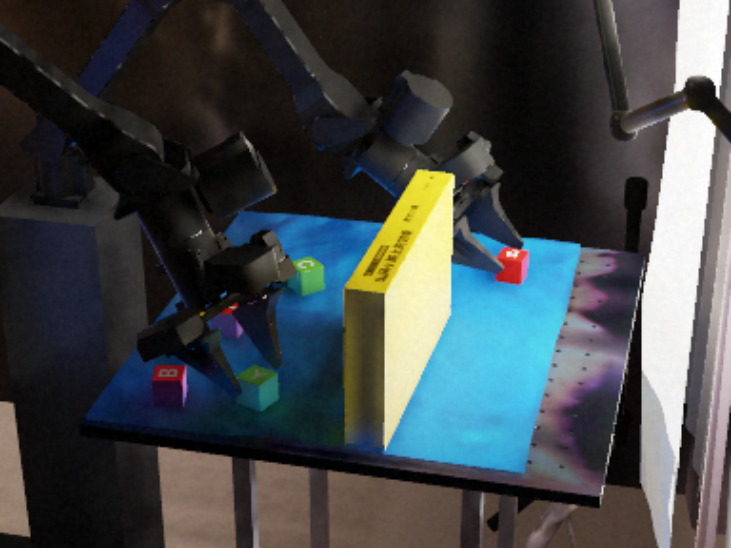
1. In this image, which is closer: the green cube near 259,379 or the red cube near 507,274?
the green cube
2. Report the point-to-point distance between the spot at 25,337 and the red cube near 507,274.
2.1 feet
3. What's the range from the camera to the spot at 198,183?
4.7 feet
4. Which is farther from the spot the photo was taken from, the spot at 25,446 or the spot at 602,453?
the spot at 25,446
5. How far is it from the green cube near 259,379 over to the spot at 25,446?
2.2 feet
